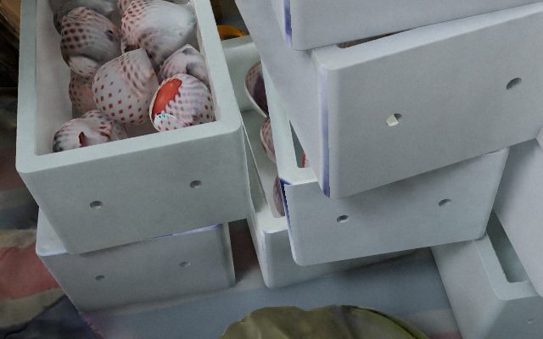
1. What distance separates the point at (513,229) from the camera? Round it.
68cm.
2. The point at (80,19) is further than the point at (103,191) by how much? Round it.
10cm.
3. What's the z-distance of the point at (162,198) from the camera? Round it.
66cm.
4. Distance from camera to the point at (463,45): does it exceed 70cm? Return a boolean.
False
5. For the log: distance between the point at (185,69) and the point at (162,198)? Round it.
16cm.
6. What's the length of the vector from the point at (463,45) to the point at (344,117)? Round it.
10cm.
